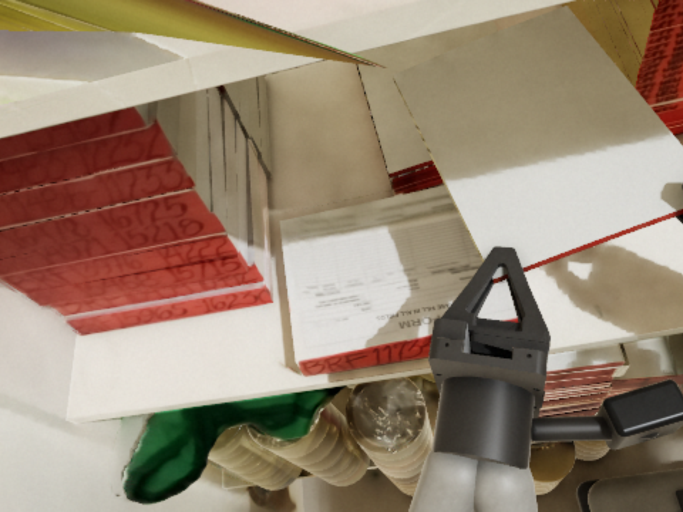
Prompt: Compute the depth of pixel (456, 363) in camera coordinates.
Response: Its depth is about 33.8 cm.

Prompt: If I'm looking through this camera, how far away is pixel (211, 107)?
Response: About 54.0 cm.

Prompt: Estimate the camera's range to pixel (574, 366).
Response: Approximately 62.9 cm.

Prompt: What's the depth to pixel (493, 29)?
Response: It's about 66.7 cm away.

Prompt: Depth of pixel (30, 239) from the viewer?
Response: Its depth is about 48.5 cm.

